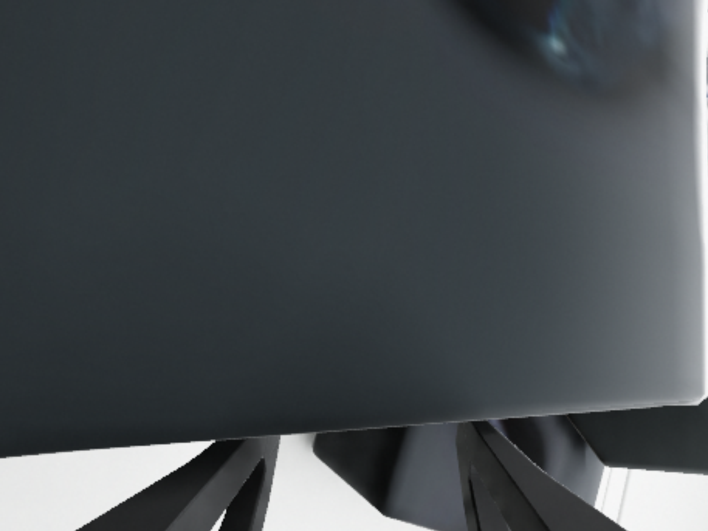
> Does the spot at (422, 482) or the spot at (259, 483) sit farther from the camera?
1: the spot at (422, 482)
2: the spot at (259, 483)
1
> Does the spot at (118, 215) or the spot at (484, 6) sit farther from the camera?
1: the spot at (118, 215)
2: the spot at (484, 6)
2
> Check: the spot at (312, 257) nearer than 30 millimeters to camera?
1: Yes
2: No
2
> From this vantage point, how far off is the spot at (333, 287)?
1: 63 millimeters
2: 40 millimeters
1
> From this vantage point, how far off is the spot at (538, 149)?
1: 78 millimeters
2: 122 millimeters
3: 50 millimeters
4: 191 millimeters
1
> Tell me how far it is between the spot at (484, 6) and the spot at (259, 483).
1: 222 millimeters
2: 113 millimeters
3: 435 millimeters
4: 57 millimeters
2
